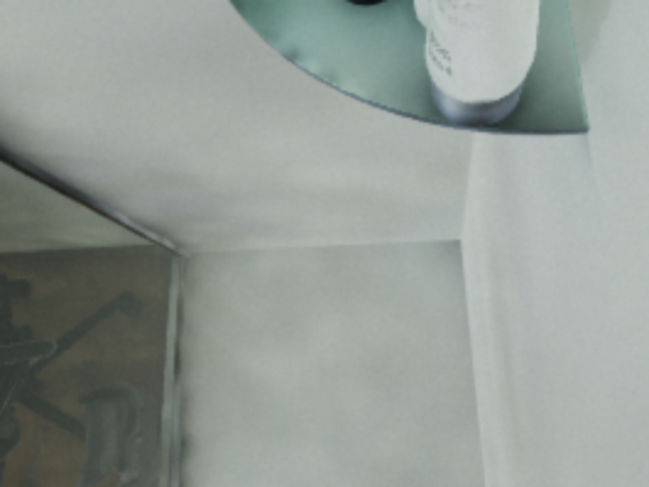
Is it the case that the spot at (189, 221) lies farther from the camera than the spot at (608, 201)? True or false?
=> True
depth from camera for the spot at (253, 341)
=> About 5.1 ft from the camera.
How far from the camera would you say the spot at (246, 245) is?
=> Roughly 5.1 ft.
